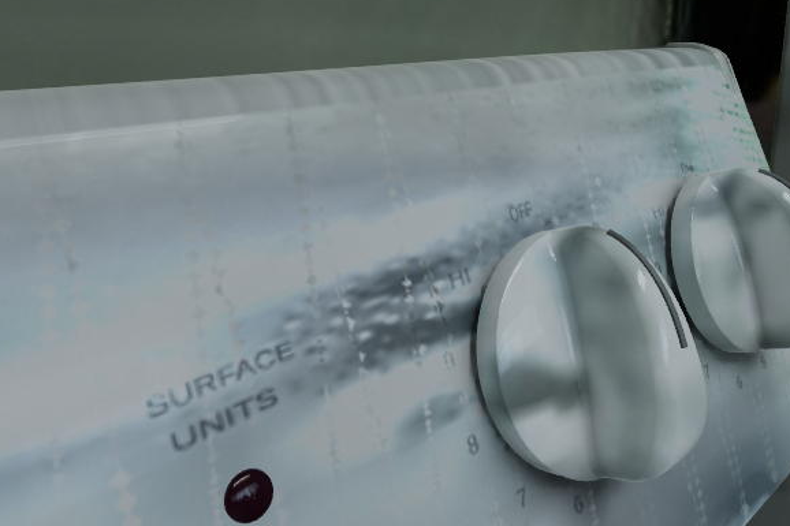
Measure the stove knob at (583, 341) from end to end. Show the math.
Actual span ~ 4.8 cm
Edges: (561, 228), (611, 478)
Span in the image = sqrt((611 - 561)**2 + (478 - 228)**2) = 255 px
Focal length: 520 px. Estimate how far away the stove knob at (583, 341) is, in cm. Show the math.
Distance = focal length * actual span / span in the image = 520 * 4.8 / 255 = 9.8 cm
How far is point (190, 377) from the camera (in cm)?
7.6
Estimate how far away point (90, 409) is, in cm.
6.9
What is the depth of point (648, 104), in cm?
15.0
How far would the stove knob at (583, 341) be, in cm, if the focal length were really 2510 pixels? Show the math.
Distance = focal length * actual span / span in the image = 2510 * 4.8 / 255 = 47.2 cm
